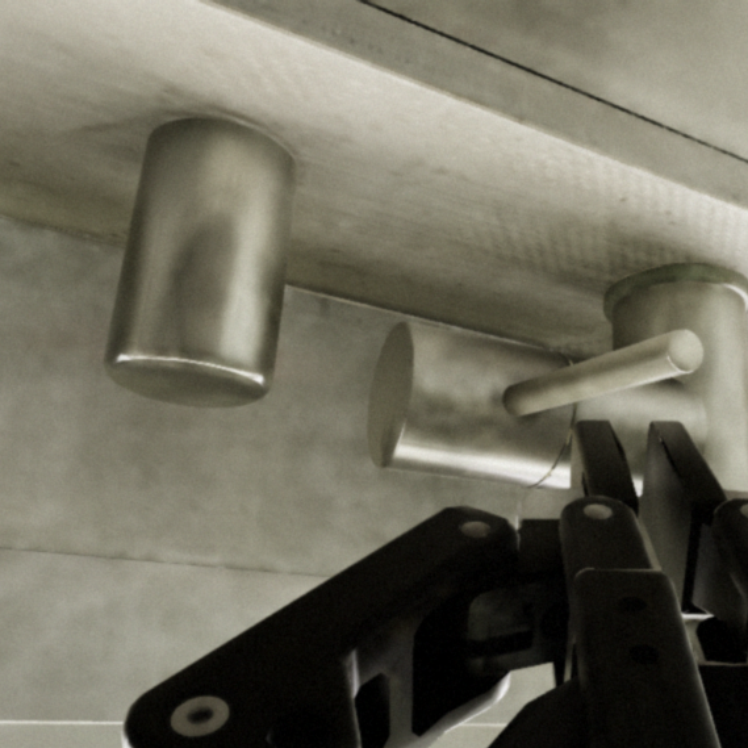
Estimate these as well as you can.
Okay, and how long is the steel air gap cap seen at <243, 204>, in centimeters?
approx. 7.5 centimeters
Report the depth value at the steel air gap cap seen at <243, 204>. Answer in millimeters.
approx. 216 millimeters
